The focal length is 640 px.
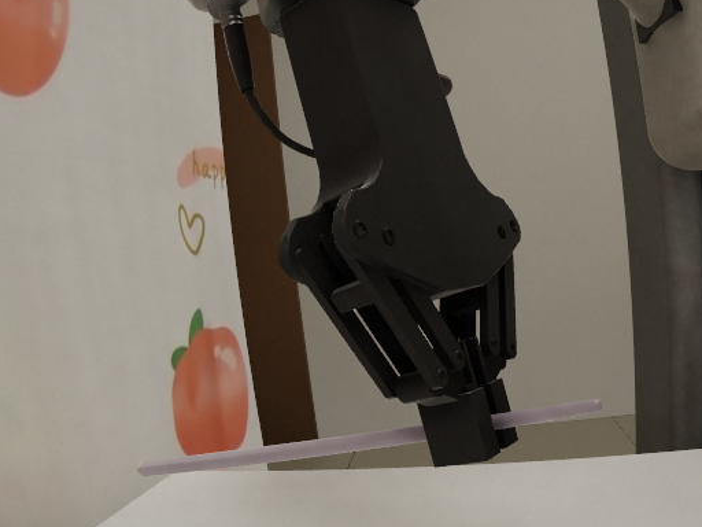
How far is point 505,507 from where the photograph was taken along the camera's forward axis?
15.31 inches

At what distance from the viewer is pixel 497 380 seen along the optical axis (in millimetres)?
179

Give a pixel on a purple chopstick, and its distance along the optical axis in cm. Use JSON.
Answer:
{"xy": [355, 442], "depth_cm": 20.4}

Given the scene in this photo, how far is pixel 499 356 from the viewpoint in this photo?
19.1 centimetres

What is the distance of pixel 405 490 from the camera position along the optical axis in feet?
1.45

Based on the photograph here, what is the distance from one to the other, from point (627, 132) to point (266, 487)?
0.51 metres

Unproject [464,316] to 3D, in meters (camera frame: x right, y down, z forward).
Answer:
(0.037, 0.017, 0.206)

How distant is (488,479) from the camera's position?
440mm

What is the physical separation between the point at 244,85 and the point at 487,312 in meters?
0.12

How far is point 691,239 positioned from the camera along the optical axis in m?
0.54

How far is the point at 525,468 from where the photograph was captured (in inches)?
17.75

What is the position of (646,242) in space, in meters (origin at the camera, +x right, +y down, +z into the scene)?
(0.303, -0.028, 0.616)

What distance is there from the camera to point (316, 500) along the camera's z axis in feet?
1.46
